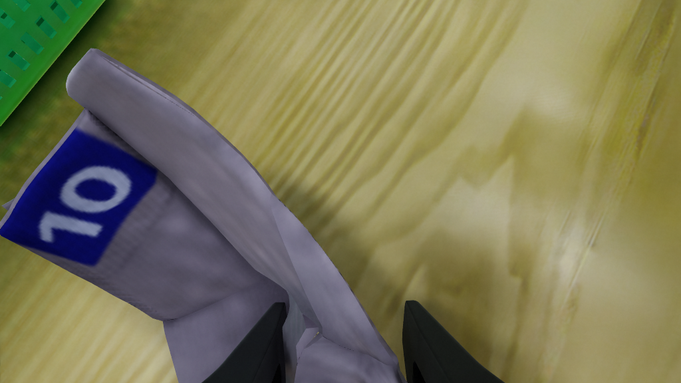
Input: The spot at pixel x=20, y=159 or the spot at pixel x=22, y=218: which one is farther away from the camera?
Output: The spot at pixel x=20, y=159.
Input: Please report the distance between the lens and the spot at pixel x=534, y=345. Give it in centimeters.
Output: 13.8cm.
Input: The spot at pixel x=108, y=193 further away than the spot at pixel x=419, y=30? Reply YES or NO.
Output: NO.
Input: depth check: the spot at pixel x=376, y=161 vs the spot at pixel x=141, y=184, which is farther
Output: The spot at pixel x=376, y=161.
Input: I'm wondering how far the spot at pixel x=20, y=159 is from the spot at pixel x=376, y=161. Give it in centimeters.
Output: 13.6cm.
